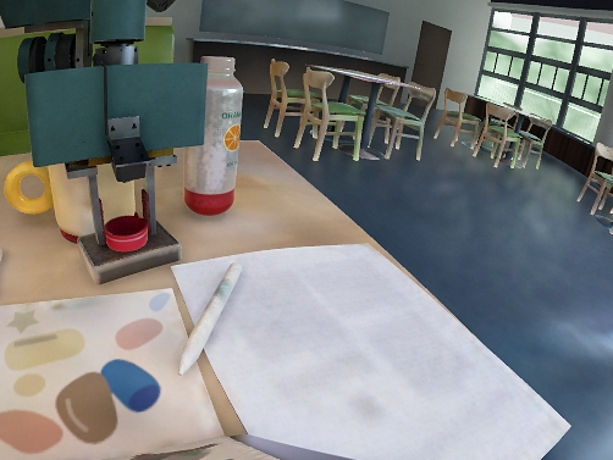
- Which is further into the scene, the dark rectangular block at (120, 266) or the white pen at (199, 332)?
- It's the dark rectangular block.
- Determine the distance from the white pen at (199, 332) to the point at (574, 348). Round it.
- It's about 188 centimetres.
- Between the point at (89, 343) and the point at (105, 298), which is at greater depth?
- I think the point at (105, 298).
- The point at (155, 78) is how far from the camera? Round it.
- Roughly 28 centimetres.
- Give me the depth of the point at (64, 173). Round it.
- Estimated at 32 centimetres.
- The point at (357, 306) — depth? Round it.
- That's 33 centimetres.
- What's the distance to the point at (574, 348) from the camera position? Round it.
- That's 147 centimetres.
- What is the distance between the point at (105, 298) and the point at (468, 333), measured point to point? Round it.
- Approximately 31 centimetres.
